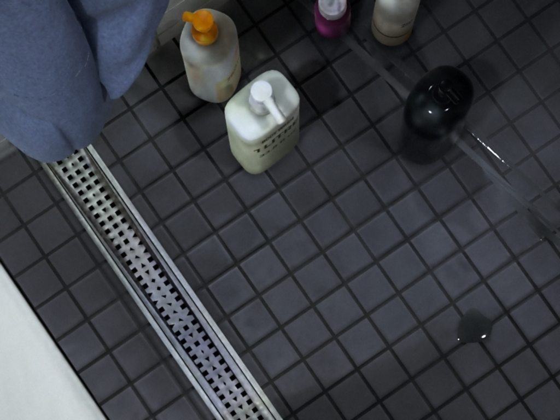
Q: Find the depth of the black bottle at pixel (440, 108). Give it in centimeters. Roughly is fine.
A: 207
Q: Give me the range from the camera to the spot at pixel (123, 79). Give it in centimeters. Roughly is fine.
A: 159
Q: How far is the small magenta bottle at pixel (328, 13) from where the picture was taken in centimeters? Roughly is fine.
A: 220
